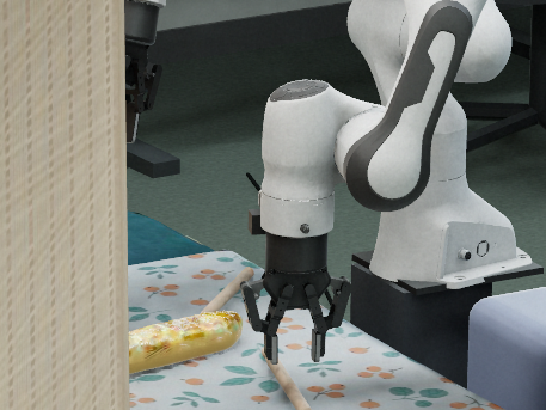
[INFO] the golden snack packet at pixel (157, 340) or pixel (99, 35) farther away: golden snack packet at pixel (157, 340)
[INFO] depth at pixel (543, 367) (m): 4.7
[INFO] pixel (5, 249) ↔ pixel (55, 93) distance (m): 0.2
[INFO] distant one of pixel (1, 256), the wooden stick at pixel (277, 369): wooden stick at pixel (277, 369)
